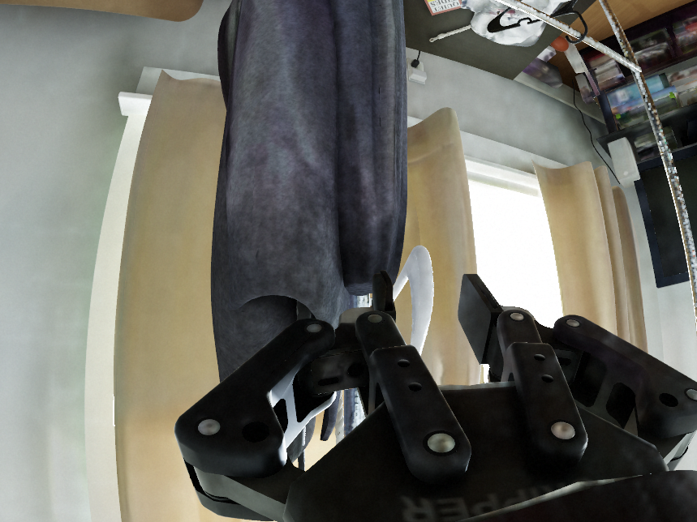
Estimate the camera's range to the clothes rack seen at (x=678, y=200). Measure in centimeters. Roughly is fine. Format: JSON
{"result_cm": 63}
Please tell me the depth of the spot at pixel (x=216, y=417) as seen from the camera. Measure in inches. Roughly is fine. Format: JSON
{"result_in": 3}
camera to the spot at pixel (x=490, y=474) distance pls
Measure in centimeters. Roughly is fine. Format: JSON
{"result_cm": 7}
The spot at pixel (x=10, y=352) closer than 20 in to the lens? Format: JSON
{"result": false}
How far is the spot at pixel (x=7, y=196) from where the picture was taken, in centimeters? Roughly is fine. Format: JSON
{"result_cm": 88}
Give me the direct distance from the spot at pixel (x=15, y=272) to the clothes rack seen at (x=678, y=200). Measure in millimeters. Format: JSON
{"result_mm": 1612}
